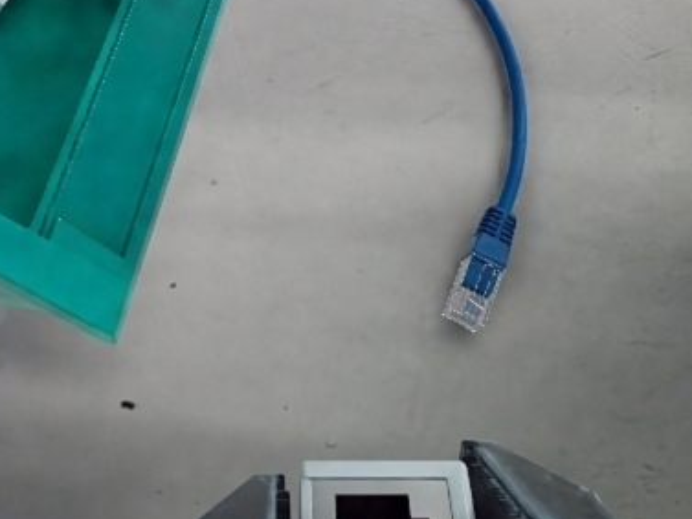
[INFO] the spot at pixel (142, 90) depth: 7.3 in.
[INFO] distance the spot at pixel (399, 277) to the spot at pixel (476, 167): 2.1 in.
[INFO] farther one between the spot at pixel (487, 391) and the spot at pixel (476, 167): The spot at pixel (476, 167).
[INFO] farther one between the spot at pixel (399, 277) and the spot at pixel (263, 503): The spot at pixel (399, 277).
